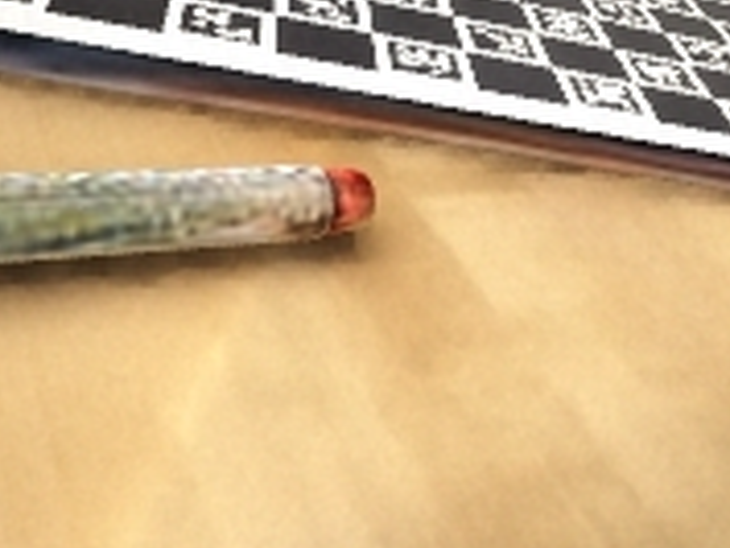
I'd like the distance from the camera to point x=14, y=331. Use inches. Tell me briefly.

Maybe 5.8 inches.

I'd like the distance from the camera to the red-capped marker near x=30, y=220. Use inches. Tell me briefly.

Maybe 5.9 inches.

I'd like the distance from the camera to point x=10, y=430. Use inches. Tell me briefly.

Maybe 5.2 inches.

I'd like the distance from the camera to point x=327, y=278. Use inches. Tell me briefly.

Maybe 6.7 inches.

I'd like the distance from the camera to point x=228, y=438. Use inches. Tell me briefly.

Maybe 5.4 inches.

